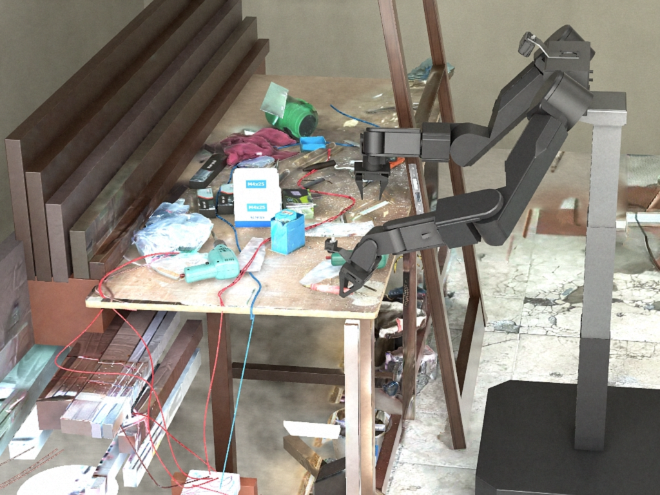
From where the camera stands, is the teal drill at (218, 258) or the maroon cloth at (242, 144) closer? the teal drill
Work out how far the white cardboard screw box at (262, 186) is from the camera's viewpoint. roughly 411 centimetres
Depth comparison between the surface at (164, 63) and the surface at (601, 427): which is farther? the surface at (164, 63)
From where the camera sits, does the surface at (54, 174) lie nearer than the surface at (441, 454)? yes
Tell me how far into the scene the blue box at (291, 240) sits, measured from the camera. roughly 399 centimetres
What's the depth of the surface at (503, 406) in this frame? roughly 438 centimetres
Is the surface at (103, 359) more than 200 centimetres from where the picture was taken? yes
